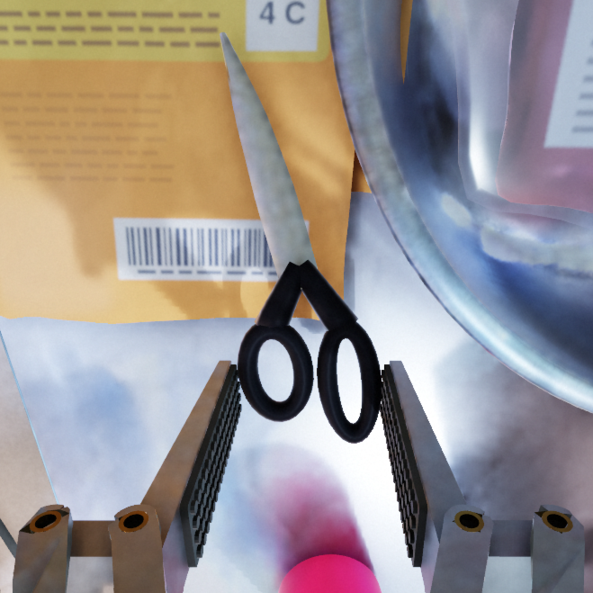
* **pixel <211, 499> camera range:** 133 millimetres
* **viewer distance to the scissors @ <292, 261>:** 170 millimetres
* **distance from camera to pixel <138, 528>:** 100 millimetres
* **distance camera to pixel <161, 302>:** 214 millimetres
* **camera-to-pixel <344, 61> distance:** 133 millimetres
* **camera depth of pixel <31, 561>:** 93 millimetres
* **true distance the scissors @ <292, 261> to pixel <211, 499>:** 80 millimetres
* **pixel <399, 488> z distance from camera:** 135 millimetres
